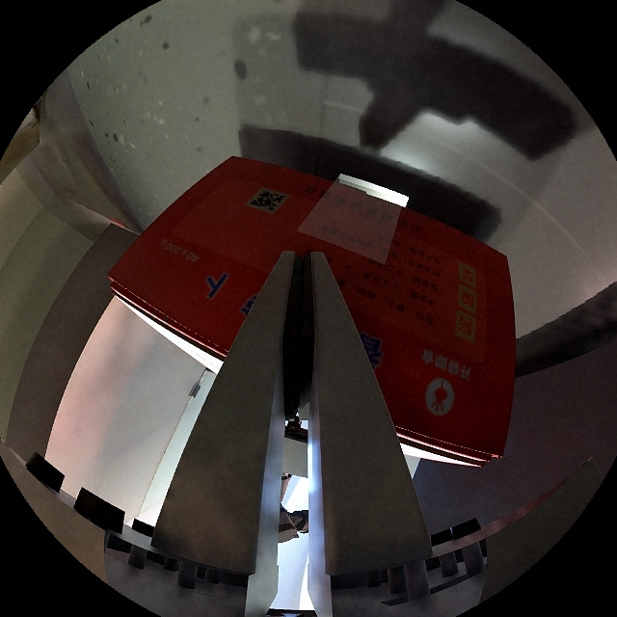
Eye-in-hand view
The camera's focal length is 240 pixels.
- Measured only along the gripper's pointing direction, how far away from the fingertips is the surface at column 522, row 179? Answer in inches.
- 2 in
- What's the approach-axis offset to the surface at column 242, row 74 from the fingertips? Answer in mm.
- 109 mm
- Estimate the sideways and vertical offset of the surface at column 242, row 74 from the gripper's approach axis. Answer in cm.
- left 5 cm; up 13 cm
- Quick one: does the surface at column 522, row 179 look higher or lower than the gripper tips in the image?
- higher
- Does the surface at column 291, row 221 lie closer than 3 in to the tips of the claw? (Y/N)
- Y
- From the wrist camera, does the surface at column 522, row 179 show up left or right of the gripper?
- right
